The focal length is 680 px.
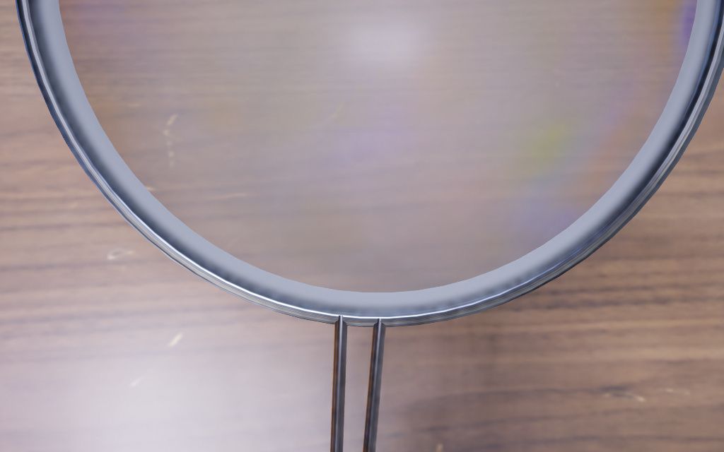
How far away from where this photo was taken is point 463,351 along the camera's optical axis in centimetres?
22.7

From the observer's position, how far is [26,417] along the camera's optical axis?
0.718 ft

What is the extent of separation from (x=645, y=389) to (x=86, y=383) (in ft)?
0.609

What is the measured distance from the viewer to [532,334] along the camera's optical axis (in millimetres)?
229

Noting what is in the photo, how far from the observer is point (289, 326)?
0.744 ft

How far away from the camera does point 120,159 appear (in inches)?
5.63

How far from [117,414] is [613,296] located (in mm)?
171

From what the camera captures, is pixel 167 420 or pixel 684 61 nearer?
pixel 684 61

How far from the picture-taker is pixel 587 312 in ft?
0.759

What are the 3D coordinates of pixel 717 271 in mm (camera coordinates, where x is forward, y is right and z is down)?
(235, 124, 16)

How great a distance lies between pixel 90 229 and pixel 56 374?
4.9 cm

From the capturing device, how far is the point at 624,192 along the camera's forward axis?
5.09 inches

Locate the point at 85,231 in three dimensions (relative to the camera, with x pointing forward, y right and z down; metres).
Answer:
(0.230, -0.094, 0.002)

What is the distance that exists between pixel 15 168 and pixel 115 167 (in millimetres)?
116

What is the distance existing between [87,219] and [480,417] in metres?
0.148

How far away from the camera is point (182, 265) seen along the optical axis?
143 millimetres

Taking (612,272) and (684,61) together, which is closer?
(684,61)

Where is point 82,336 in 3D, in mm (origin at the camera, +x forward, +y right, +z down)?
(224, -93, 37)

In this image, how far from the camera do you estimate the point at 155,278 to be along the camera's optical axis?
228mm

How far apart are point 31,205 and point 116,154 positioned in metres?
0.108
